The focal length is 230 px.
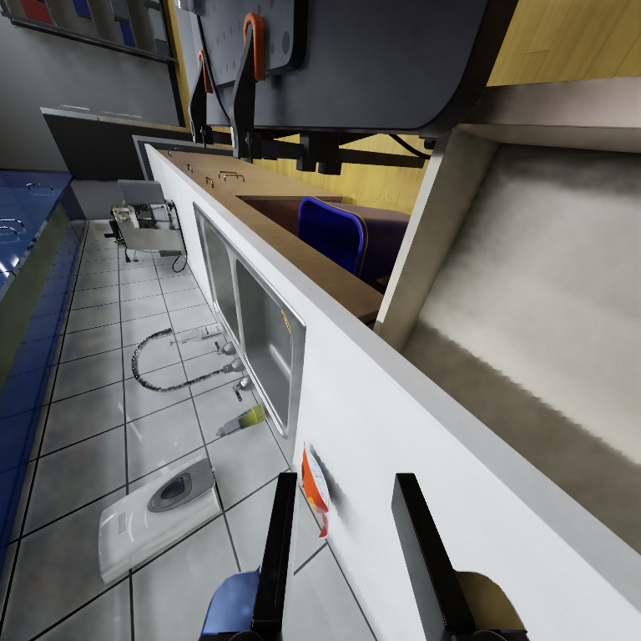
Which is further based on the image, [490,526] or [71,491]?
[71,491]

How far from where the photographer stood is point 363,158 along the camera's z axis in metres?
0.34

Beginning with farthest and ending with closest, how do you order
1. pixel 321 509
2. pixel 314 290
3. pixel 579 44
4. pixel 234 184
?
pixel 234 184
pixel 579 44
pixel 321 509
pixel 314 290

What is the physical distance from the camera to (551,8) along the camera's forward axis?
60.5cm

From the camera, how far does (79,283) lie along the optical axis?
4.414 ft

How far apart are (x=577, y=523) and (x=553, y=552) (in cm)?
2.5

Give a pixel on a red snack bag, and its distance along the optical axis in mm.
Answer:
(321, 495), 399 mm

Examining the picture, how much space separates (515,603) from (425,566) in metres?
0.24

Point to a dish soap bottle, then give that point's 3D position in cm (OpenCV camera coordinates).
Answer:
(233, 425), at (-28.3, 34.0, 74.3)

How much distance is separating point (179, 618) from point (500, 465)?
0.73 meters

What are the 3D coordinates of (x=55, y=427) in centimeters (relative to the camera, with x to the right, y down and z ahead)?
(-84.4, 34.1, 72.8)

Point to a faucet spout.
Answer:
[142, 382]

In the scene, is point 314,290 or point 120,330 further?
point 120,330

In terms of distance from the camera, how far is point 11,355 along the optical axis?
0.71 meters

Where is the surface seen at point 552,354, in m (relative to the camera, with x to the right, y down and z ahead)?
(0.255, 0.037, 0.252)

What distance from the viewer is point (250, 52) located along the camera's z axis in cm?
20.9

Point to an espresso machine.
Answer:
(147,236)

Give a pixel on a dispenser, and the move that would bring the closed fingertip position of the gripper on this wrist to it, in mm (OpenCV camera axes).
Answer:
(199,476), offset (-317, 329, 486)

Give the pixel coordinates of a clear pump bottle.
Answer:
[208,331]

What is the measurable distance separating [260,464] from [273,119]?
82.6 centimetres

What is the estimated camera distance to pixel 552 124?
5.17 inches

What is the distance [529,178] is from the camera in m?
0.23

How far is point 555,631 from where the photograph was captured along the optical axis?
16.5 cm
